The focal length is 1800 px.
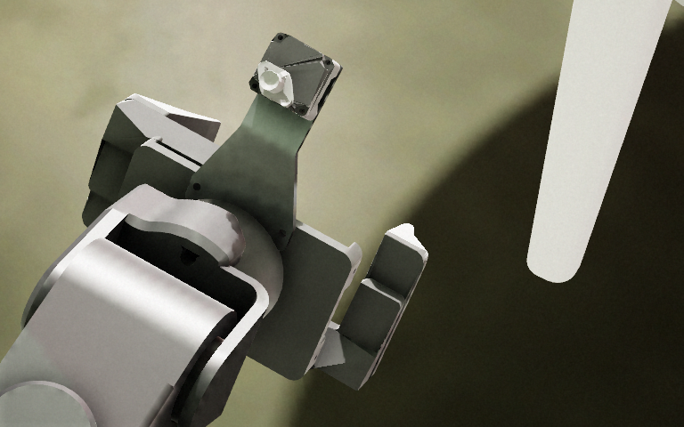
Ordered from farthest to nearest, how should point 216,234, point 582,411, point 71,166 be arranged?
point 71,166
point 582,411
point 216,234

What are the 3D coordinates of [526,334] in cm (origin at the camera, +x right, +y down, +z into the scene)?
(17.6, 11.5, 170.9)

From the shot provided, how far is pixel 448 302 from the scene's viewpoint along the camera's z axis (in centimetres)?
173.1

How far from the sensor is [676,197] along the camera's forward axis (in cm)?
179.8

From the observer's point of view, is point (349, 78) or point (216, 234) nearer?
point (216, 234)

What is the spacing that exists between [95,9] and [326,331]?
125.7 centimetres

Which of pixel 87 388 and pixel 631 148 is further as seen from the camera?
pixel 631 148

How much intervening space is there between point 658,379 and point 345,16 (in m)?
0.539

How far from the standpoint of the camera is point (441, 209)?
1.794m

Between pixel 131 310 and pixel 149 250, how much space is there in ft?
0.165

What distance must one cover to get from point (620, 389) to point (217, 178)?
1017mm

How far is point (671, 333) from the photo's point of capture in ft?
5.603

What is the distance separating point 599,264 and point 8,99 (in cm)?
63.8

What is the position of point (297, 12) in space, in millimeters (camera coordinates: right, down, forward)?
(-48, -218, 1947)

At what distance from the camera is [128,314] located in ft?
2.104

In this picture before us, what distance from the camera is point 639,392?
1.671m

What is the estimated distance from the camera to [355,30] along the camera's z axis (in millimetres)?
1931

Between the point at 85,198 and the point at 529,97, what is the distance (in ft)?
1.546

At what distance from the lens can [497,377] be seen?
5.520ft

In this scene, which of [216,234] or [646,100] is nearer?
[216,234]

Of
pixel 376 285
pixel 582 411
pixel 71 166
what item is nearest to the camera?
pixel 376 285

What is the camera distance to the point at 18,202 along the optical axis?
1806mm

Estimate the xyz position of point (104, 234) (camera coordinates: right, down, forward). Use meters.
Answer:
(-0.089, 0.008, 0.675)
